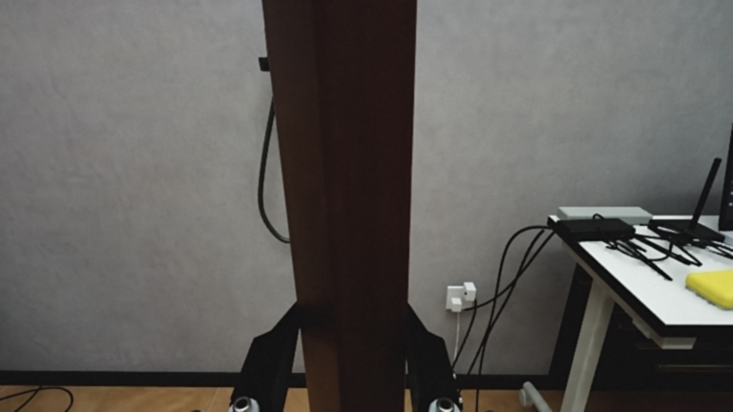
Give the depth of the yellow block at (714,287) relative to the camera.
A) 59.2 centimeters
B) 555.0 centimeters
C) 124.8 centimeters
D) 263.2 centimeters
A
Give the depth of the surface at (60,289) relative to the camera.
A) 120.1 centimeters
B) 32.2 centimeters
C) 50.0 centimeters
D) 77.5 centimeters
A
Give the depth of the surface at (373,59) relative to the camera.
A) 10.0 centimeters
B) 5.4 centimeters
A
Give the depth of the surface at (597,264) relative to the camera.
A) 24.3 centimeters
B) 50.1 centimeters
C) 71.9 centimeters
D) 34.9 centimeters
C
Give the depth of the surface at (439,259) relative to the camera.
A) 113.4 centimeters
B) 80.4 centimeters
A
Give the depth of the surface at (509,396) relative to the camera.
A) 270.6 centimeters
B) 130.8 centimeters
B
